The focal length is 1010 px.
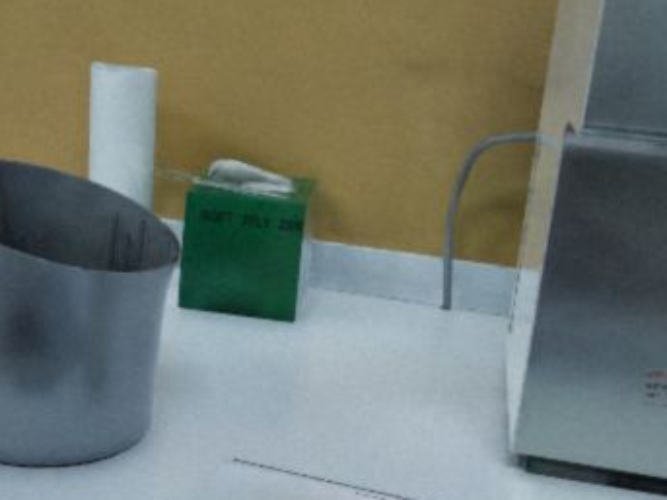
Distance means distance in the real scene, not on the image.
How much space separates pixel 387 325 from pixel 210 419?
0.282 metres

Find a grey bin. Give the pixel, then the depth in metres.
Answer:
(69, 358), 0.634 metres

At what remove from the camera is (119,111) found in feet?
3.141

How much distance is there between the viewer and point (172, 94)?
1.078 metres

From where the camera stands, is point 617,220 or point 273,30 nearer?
point 617,220

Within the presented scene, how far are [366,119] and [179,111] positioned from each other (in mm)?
202

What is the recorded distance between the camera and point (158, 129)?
1090 millimetres

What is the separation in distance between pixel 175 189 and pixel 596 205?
0.559 metres

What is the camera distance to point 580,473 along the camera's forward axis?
719 mm

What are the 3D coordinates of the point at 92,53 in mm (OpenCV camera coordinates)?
(-259, -211, 1079)

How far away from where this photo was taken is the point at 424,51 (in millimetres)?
1028

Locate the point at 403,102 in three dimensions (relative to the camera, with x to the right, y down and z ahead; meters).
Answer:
(0.072, -0.153, 1.045)

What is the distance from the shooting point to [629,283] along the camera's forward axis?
0.675 m

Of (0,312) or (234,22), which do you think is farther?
(234,22)

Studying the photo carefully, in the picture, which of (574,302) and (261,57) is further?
(261,57)

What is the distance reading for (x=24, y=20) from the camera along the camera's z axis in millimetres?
1080

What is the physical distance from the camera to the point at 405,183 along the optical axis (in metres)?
1.067

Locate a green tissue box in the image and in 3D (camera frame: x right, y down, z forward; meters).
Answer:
(267,261), at (-0.062, 0.011, 0.950)

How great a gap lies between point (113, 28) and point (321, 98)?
23.5 centimetres
